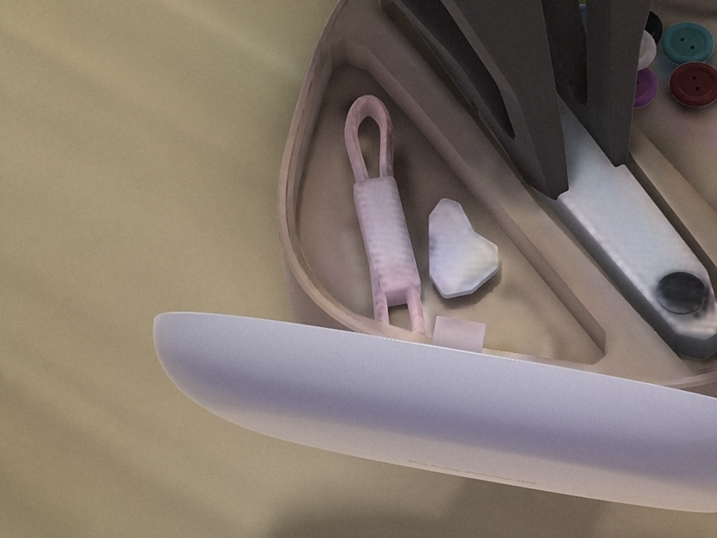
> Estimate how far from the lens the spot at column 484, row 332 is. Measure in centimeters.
around 44.5 centimeters
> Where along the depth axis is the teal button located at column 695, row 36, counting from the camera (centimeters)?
around 60.6 centimeters
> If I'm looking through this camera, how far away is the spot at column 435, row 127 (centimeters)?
around 58.8 centimeters
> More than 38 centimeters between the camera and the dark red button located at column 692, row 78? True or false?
true
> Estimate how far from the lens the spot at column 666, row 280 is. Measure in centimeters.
around 56.2 centimeters
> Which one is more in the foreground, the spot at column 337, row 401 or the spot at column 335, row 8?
the spot at column 337, row 401
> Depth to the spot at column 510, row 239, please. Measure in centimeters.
around 58.1 centimeters
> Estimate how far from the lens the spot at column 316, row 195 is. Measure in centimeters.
around 58.9 centimeters
